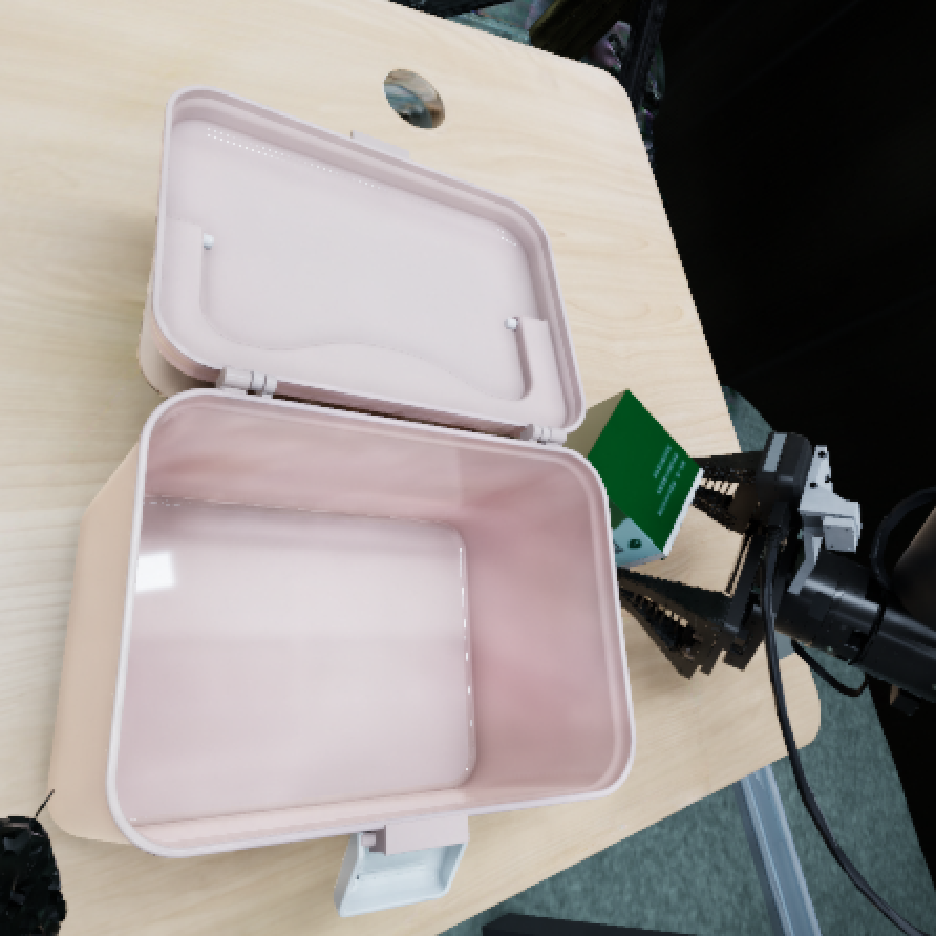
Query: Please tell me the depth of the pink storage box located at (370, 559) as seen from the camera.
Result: ~471 millimeters.
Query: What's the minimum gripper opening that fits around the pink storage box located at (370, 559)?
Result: ~225 millimeters.
